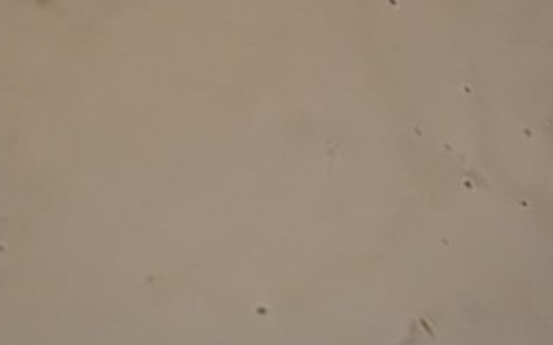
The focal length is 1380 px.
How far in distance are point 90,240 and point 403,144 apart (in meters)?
0.08

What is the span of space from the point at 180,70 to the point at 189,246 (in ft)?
0.18

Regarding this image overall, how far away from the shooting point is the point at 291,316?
1.020 ft

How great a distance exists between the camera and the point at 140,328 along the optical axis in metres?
0.30

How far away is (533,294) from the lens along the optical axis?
1.064 ft

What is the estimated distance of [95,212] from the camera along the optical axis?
32.1cm

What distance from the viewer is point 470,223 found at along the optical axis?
1.098 feet

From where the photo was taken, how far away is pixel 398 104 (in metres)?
0.35

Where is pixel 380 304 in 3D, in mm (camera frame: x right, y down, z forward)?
(24, 30, 316)

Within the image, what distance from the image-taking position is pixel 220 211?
326mm

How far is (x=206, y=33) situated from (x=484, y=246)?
0.301ft

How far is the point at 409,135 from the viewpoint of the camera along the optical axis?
1.146 ft

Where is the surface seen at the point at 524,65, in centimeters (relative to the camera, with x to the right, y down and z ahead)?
(6.7, -2.9, 37.1)

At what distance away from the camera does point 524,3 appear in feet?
1.27

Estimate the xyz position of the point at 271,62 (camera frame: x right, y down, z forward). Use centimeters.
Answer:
(-0.1, -2.8, 35.8)
